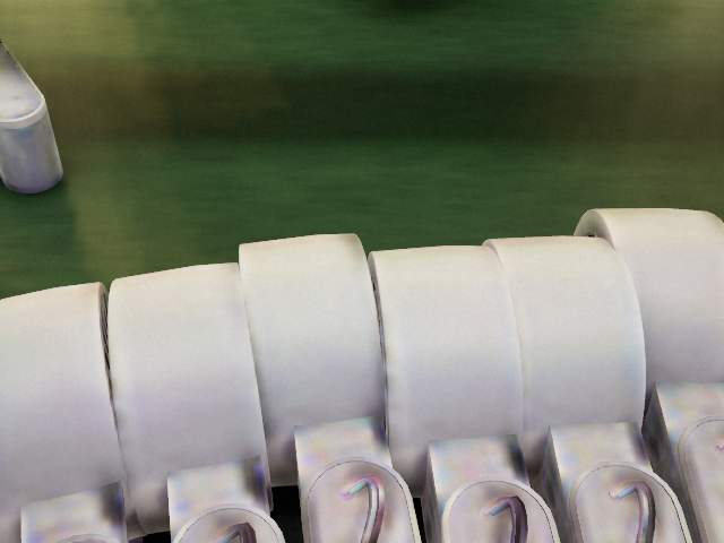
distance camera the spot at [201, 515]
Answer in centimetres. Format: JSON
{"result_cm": 17.6}

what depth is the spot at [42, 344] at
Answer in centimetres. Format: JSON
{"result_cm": 18.7}

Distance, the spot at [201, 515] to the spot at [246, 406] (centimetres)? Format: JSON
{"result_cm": 2.6}

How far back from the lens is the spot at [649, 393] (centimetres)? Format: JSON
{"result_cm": 21.0}

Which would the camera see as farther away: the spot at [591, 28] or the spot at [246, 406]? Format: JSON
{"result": "spot at [591, 28]"}

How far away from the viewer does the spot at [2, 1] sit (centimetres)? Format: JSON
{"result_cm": 49.4}

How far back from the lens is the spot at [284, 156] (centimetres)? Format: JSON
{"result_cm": 37.1}

